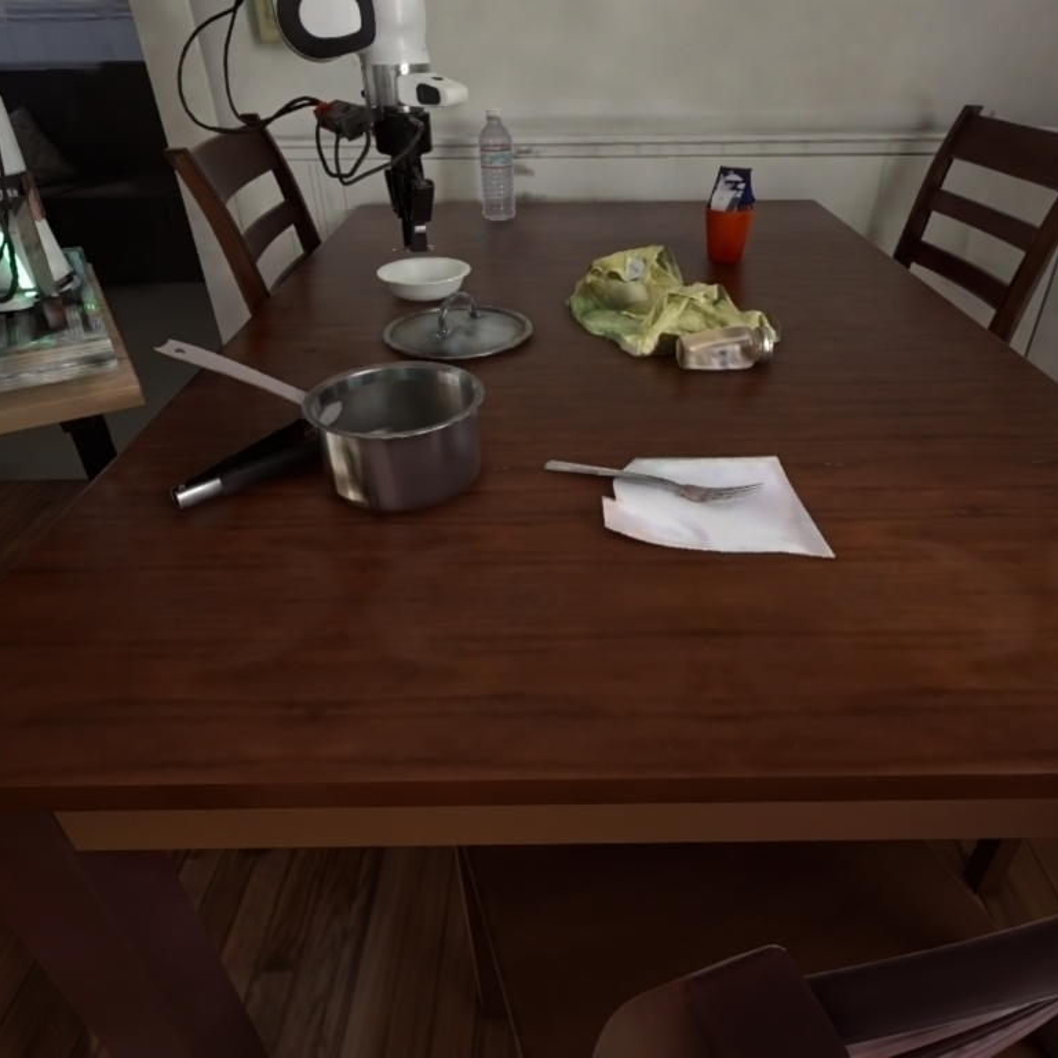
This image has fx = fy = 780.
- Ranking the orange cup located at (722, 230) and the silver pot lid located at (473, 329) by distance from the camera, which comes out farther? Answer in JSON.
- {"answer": "orange cup"}
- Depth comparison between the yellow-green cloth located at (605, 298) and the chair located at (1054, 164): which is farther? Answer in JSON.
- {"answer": "chair"}
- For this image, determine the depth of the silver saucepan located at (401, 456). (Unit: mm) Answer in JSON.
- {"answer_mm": 632}
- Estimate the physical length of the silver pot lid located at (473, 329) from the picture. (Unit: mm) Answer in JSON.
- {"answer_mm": 190}
